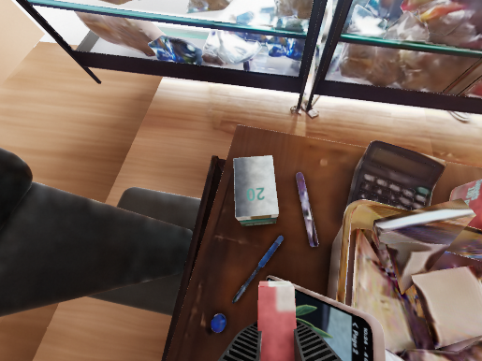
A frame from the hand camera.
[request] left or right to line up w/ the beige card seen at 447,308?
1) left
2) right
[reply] 2)
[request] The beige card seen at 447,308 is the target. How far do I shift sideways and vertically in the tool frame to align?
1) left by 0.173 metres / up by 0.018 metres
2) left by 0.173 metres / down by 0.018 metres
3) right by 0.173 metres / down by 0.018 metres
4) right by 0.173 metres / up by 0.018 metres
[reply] 3)
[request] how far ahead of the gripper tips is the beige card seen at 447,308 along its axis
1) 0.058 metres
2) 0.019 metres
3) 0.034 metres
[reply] 1)
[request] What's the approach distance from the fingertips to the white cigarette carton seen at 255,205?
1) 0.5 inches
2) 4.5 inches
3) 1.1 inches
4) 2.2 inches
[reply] 2)
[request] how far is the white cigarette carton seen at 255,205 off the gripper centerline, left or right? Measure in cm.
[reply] left by 2.0 centimetres
